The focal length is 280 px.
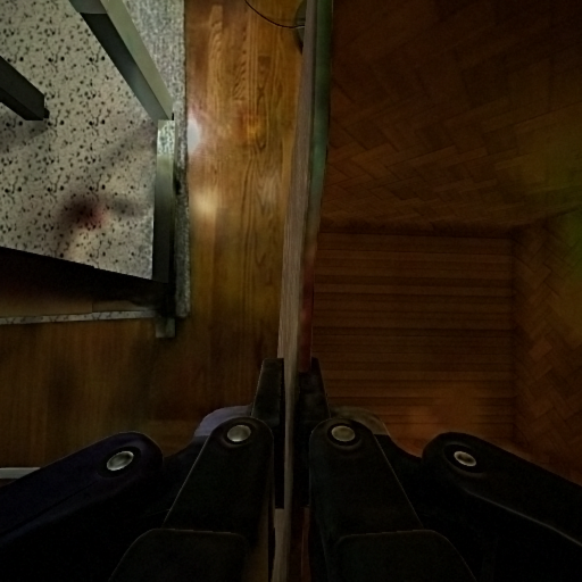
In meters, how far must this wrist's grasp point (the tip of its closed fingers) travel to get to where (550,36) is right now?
0.180

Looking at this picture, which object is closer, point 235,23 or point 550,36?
point 550,36

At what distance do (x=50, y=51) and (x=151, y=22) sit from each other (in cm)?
42.2

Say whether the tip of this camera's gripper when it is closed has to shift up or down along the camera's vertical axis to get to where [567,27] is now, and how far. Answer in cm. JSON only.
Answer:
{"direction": "up", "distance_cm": 14.0}

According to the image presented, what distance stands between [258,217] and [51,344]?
3.077ft

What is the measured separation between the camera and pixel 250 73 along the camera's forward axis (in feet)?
3.870

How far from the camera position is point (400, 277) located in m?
0.393

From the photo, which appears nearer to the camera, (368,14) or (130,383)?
(368,14)

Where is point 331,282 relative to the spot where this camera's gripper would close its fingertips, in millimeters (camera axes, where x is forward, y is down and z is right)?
(291, -44, 55)

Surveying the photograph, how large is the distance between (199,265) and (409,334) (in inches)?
36.25

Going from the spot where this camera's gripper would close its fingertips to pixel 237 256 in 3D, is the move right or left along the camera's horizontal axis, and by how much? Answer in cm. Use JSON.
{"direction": "left", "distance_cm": 21.6}

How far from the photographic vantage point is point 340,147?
0.676ft

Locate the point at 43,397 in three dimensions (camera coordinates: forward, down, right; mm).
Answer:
(1077, 404, -940)

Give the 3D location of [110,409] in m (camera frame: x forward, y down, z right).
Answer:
(1.083, 0.454, -0.689)

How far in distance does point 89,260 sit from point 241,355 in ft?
2.285

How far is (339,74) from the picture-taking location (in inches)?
5.56

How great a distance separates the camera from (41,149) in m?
1.119

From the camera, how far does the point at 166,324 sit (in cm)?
110.1

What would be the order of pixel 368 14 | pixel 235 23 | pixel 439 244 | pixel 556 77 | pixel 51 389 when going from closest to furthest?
pixel 368 14 < pixel 556 77 < pixel 439 244 < pixel 51 389 < pixel 235 23

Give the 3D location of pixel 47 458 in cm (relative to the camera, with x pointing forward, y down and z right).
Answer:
(106.5, 63.0, -91.7)

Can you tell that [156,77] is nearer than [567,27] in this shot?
No

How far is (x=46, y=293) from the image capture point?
514mm

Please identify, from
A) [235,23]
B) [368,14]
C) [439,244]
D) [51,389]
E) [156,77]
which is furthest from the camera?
[235,23]

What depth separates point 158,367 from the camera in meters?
1.099

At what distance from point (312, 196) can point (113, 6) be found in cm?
104.1

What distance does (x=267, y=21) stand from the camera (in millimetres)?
1195

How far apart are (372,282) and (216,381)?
896 mm
